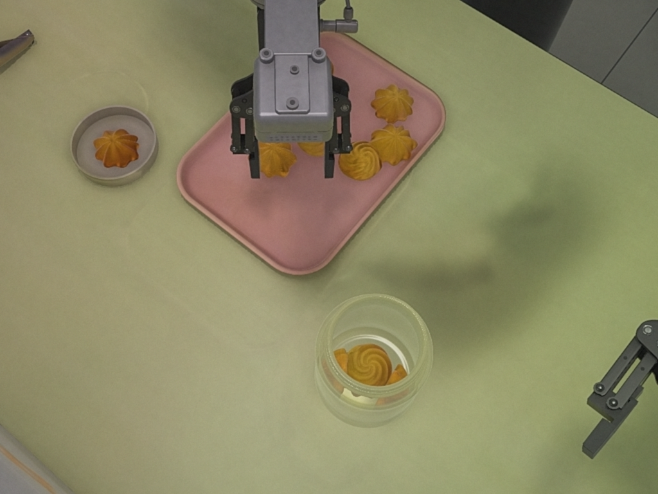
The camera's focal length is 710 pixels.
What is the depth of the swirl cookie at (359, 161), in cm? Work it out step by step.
Actual size ≈ 3.9 cm
Edge pixels: (346, 175), (374, 147)
Size in the image = √((374 - 346)² + (175 - 147)²) = 40 px
Depth = focal length × actual size / size in the image = 710 × 3.9 / 40 = 69.2 cm
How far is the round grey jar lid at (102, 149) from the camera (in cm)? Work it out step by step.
Actual size ≈ 8.1 cm
Edge pixels: (72, 160), (156, 132)
Size in the image = √((156 - 72)² + (160 - 132)²) = 89 px
Depth = focal length × actual size / size in the image = 710 × 8.1 / 89 = 64.6 cm
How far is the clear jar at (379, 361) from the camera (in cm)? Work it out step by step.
Actual size ≈ 8.3 cm
Edge pixels: (315, 361), (432, 361)
Size in the image = 432 - 315 = 117 px
Depth = focal length × actual size / size in the image = 710 × 8.3 / 117 = 50.4 cm
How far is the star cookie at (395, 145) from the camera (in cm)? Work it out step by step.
Actual size ≈ 3.9 cm
Edge pixels: (382, 128), (406, 160)
Size in the image = √((406 - 382)² + (160 - 128)²) = 40 px
Depth = focal length × actual size / size in the image = 710 × 3.9 / 40 = 69.2 cm
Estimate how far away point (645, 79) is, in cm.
161.6
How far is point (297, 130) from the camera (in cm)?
38.7
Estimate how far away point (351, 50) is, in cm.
72.6
